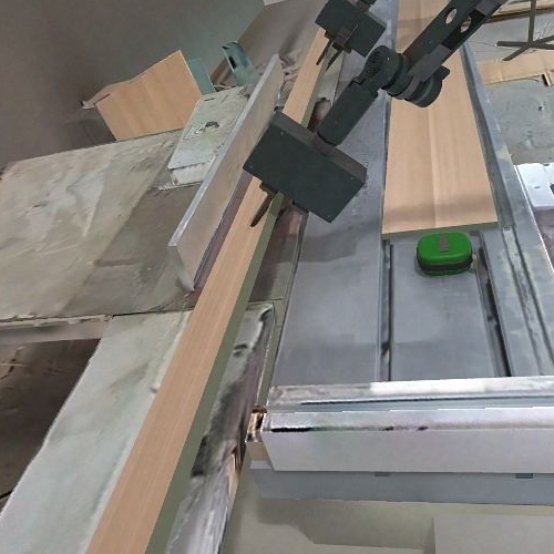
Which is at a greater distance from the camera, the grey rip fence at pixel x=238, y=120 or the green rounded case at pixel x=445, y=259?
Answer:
The grey rip fence is deeper.
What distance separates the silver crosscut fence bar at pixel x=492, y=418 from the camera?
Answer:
Approximately 519 mm.
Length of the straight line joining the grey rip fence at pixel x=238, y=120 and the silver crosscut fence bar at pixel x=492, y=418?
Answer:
It's about 920 mm.
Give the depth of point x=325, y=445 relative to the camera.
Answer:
Somewhere near 563 mm.
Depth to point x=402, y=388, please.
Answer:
About 571 mm from the camera.
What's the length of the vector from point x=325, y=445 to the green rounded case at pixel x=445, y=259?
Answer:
About 335 mm.
